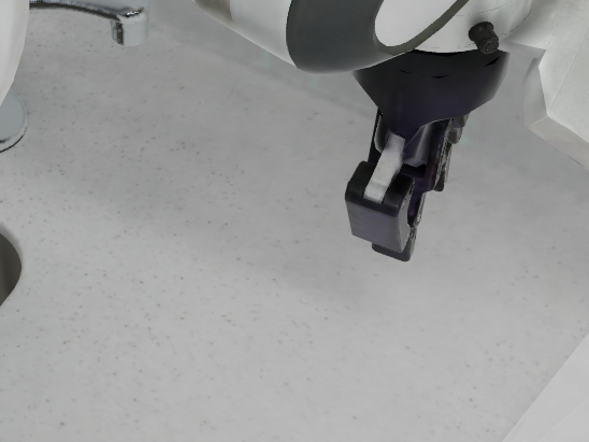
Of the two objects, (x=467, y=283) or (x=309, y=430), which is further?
(x=467, y=283)

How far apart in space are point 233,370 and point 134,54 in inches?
10.43

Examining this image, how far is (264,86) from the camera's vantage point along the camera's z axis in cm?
106.1

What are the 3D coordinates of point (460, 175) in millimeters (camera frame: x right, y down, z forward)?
(107, -29, 1026)

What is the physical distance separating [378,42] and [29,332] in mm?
403

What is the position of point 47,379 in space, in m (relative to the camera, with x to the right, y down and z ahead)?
(-0.137, 0.088, 0.886)

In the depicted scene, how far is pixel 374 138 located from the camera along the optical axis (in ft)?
2.45

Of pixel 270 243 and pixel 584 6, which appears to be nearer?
pixel 584 6

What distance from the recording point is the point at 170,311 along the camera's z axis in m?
0.93

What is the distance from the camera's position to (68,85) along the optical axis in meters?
1.04

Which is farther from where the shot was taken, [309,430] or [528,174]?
[528,174]

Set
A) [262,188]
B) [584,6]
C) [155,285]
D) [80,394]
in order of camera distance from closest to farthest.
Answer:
[584,6]
[80,394]
[155,285]
[262,188]

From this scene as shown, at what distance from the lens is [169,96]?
1.04m

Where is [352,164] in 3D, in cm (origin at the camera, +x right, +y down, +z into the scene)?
(3.7, -3.6, 102.2)

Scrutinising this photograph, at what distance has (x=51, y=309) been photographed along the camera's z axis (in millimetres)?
919

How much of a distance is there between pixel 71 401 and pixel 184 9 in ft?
1.01

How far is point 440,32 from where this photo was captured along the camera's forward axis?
2.197 ft

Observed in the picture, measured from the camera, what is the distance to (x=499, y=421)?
90.1cm

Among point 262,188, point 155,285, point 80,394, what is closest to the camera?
point 80,394

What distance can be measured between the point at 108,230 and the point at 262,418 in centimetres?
16.1

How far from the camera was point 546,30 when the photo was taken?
68.5cm

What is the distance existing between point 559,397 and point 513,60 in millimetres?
207

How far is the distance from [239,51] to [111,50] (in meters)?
0.09
